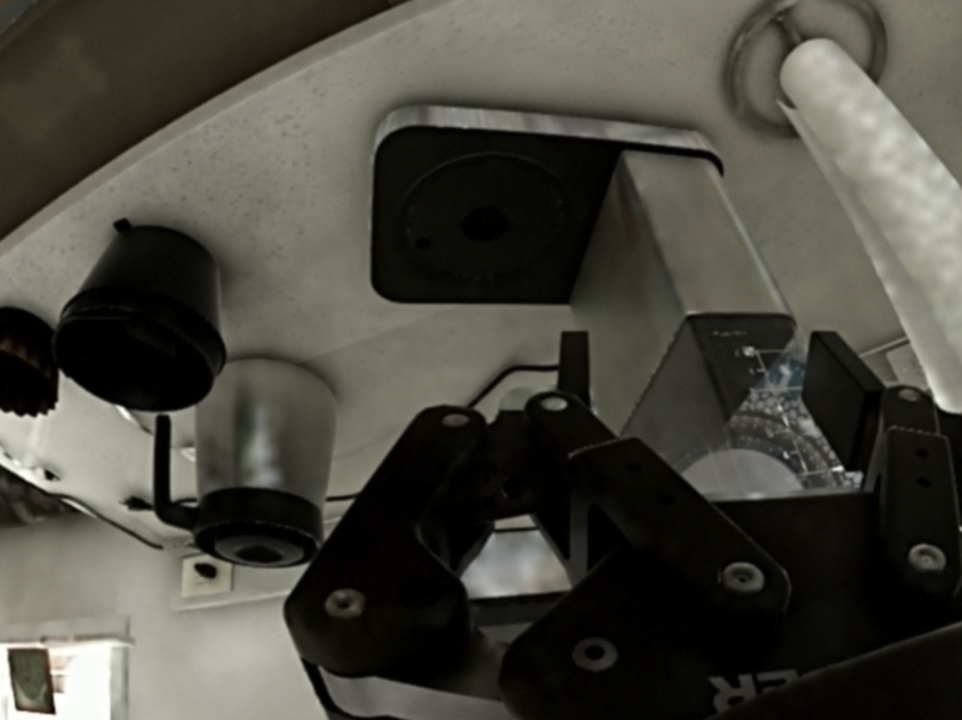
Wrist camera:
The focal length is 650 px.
> The gripper should point straight at the metal paper towel holder at (749, 30). How far must it move in each in-plane direction?
[A] right by 9 centimetres, down by 11 centimetres [B] right by 9 centimetres, up by 11 centimetres [C] left by 9 centimetres, down by 11 centimetres [D] left by 9 centimetres, up by 11 centimetres
B
> Alignment to the white paper towel roll at (912, 216), two components please: lateral and vertical.
[A] right by 16 centimetres, up by 1 centimetre [B] left by 16 centimetres, up by 1 centimetre
A
> For alignment with the spot at (746, 166), how should the TCP move sideways and vertically in the tool frame?
[A] right by 11 centimetres, up by 0 centimetres [B] left by 11 centimetres, up by 0 centimetres
A
> The spot at (746, 166): still ahead of the fingertips after they advance 80 centimetres in the direction they face?
[A] No [B] Yes
A
